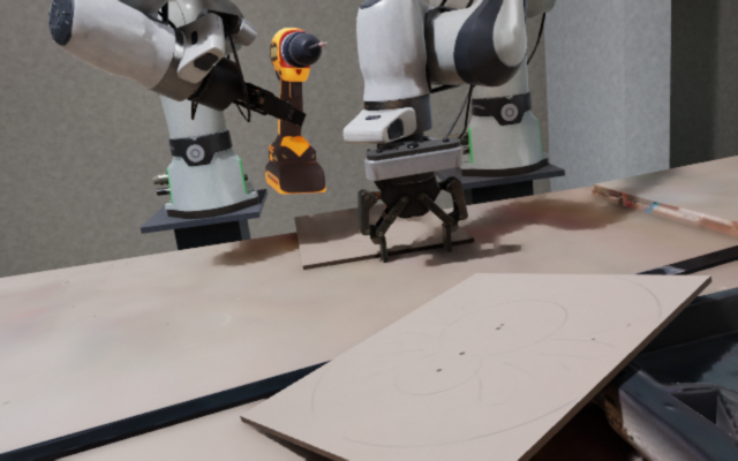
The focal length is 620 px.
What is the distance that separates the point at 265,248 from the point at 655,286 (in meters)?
0.64

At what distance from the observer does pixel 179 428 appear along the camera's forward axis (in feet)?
1.71

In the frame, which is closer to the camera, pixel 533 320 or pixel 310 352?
pixel 533 320

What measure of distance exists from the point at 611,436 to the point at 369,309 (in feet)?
1.08

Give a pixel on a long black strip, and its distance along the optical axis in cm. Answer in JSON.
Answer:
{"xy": [257, 393], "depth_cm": 55.0}

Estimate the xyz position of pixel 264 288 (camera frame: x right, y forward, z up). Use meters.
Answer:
(-0.139, 0.829, -0.078)

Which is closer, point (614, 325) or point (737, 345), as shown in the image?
point (614, 325)

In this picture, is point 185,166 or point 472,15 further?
point 185,166

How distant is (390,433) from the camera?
416 mm

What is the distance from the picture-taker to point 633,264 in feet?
2.48

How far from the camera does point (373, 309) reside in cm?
71.7

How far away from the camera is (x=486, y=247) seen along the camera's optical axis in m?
0.89

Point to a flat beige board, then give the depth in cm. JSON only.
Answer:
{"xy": [391, 387], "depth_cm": 48.4}

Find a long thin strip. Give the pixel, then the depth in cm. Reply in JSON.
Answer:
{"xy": [693, 220], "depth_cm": 86.2}

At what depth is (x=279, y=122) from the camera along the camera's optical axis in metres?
0.98

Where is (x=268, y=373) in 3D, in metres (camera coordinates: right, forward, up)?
(-0.097, 0.596, -0.138)

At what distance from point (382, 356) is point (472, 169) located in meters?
0.79

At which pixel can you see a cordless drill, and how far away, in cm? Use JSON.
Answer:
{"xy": [286, 163], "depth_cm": 93.3}

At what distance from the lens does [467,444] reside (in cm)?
37.7

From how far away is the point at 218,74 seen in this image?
33.46 inches

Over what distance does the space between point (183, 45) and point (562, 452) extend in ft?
2.16
